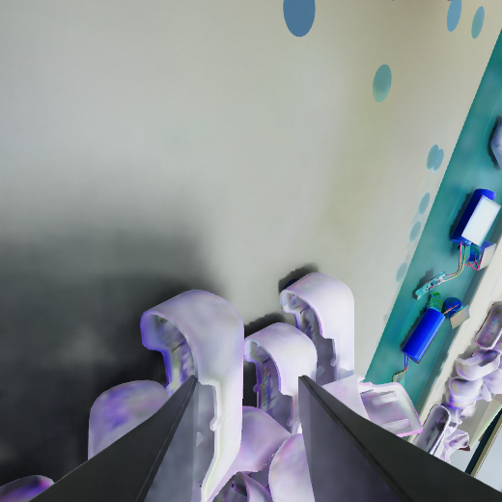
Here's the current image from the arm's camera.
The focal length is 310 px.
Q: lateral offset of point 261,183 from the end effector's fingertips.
Right by 0.007 m.
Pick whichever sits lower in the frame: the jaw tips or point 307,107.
The jaw tips.
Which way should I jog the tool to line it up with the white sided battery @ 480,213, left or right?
Right.
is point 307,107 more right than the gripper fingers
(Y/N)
Y.
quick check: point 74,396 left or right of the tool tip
Left.
